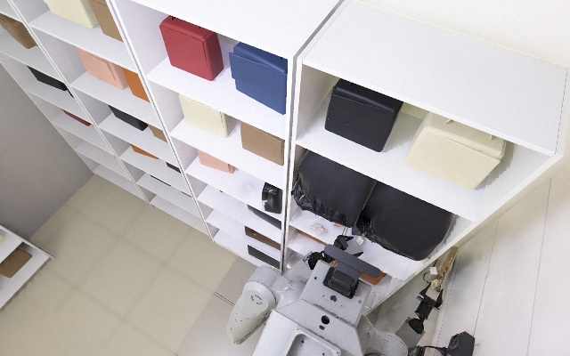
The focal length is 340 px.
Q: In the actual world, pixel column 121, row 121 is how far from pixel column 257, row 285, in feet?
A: 5.0 feet
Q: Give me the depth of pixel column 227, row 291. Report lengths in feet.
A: 8.6 feet
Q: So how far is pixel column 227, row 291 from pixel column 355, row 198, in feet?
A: 5.7 feet
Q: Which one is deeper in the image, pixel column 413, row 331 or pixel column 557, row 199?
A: pixel column 413, row 331
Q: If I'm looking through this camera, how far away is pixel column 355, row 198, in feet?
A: 4.1 feet
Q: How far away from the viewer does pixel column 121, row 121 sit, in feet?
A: 6.8 feet
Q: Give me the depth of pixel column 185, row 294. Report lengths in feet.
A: 8.5 feet
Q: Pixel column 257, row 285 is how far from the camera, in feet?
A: 3.6 feet
